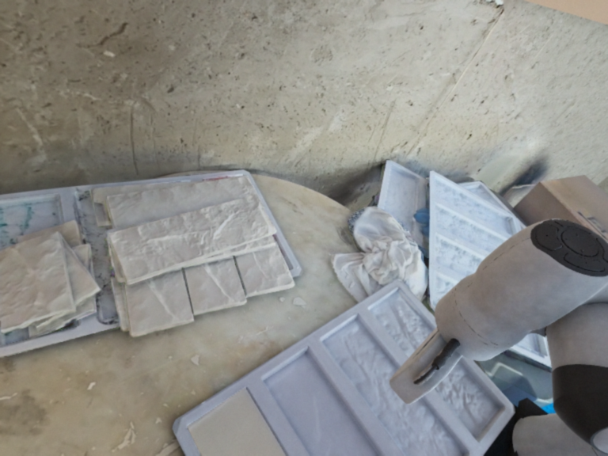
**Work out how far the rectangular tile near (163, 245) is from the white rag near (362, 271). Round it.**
17 inches

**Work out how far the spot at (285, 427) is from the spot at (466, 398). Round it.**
14 inches

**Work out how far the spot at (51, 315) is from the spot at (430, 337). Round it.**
22 inches

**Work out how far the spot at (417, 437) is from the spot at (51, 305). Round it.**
25 inches

